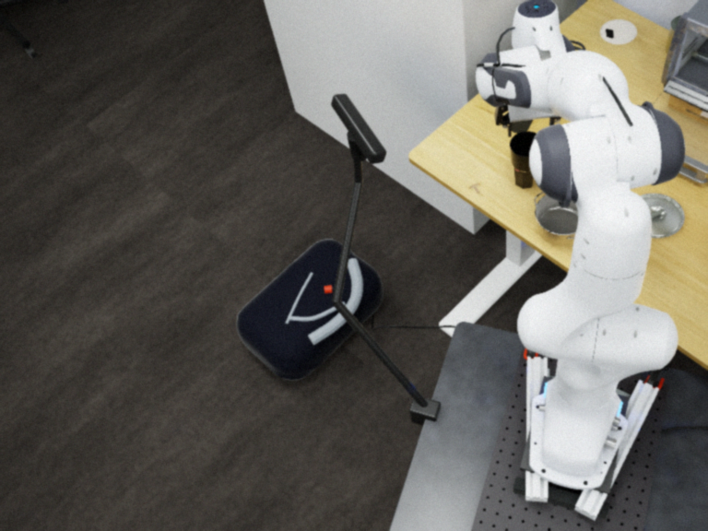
The z-distance from the camera to point <570, 20> is 2.25 m.
Point <305, 521> and point <703, 58> differ in depth, and the closer of them is point <703, 58>.
Of point <656, 294> and point <135, 442>, the camera is farther from point <135, 442>.
The camera depth at point <489, 461> is 1.73 m.
Straight-line distance, point <302, 76> to point <656, 294>: 1.72 m.
The distance from the camera to point <302, 76> is 3.08 m.
